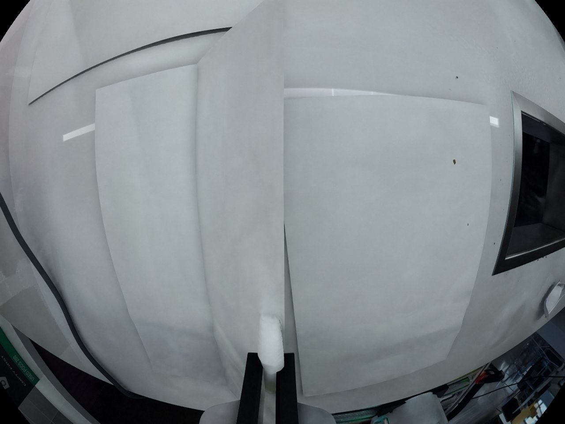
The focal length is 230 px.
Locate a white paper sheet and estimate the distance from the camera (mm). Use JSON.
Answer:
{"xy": [185, 264], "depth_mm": 149}

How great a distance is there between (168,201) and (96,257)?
0.108 m

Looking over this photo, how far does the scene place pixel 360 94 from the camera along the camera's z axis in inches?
4.90

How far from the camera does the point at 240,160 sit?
0.276ft

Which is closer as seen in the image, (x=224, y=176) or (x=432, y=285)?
(x=224, y=176)

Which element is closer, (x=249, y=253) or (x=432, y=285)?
(x=249, y=253)

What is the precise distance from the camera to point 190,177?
0.133 m

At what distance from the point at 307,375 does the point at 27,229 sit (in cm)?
37.0

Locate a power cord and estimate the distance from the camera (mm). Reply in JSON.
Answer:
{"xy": [123, 390], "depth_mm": 207}

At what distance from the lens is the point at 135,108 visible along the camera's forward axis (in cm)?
12.3

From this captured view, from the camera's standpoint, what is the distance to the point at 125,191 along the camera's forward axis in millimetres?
138

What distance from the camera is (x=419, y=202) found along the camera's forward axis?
140 mm

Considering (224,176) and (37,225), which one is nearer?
(224,176)

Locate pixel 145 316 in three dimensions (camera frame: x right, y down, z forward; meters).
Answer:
(-0.125, 0.095, 0.166)

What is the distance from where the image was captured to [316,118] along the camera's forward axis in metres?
0.127

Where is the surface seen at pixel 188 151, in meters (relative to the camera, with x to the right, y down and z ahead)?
(-0.058, -0.037, 0.129)

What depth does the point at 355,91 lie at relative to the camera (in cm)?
12.4

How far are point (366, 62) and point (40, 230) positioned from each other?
0.349 meters

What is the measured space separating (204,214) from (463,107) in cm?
20.0
